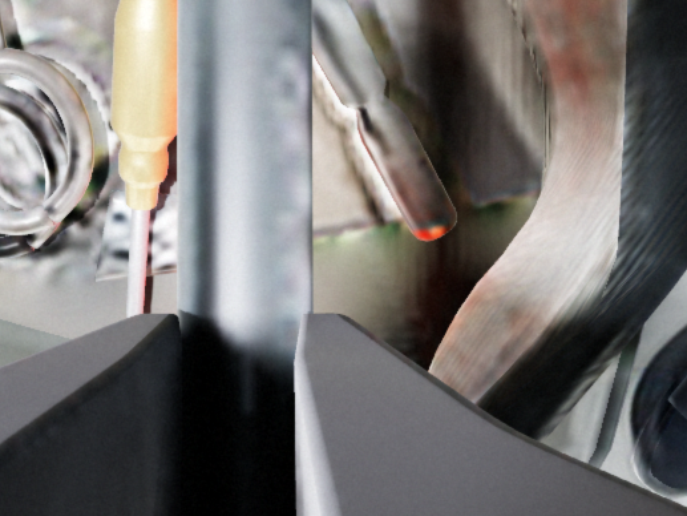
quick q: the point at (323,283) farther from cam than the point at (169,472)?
Yes
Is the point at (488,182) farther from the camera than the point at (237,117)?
Yes
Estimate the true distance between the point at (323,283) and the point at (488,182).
About 0.032 meters
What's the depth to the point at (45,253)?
About 0.184 meters
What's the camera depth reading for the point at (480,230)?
About 0.198 meters
